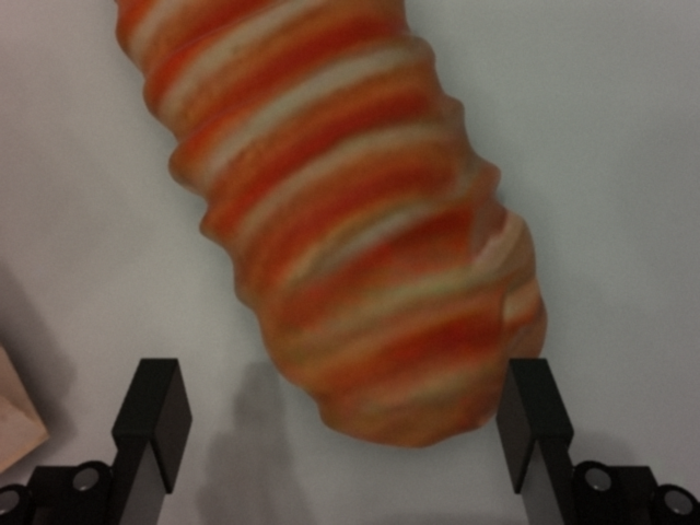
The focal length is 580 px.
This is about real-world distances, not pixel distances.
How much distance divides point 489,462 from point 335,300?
0.061m

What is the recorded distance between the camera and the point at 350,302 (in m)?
0.112

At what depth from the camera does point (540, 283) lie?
0.147 meters

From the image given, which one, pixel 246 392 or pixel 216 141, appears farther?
pixel 246 392

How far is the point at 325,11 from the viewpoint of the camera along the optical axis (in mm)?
123

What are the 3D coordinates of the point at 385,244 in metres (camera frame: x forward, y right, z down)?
(0.115, 0.007, -0.004)

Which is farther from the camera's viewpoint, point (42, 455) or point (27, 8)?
point (27, 8)

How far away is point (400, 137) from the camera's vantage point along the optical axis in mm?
118

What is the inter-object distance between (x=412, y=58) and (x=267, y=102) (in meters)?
0.034

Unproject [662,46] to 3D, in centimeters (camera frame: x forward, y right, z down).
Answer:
(15.9, 8.6, -6.0)

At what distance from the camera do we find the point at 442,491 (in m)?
0.138

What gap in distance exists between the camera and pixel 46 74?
15.8 cm

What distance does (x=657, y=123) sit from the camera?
0.508ft

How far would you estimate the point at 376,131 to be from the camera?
118mm

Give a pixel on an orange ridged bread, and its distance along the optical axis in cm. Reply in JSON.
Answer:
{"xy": [422, 329], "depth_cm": 11.3}

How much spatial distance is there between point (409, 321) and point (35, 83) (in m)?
0.124

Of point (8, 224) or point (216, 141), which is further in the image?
point (8, 224)

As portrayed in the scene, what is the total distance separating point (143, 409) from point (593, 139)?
129 mm
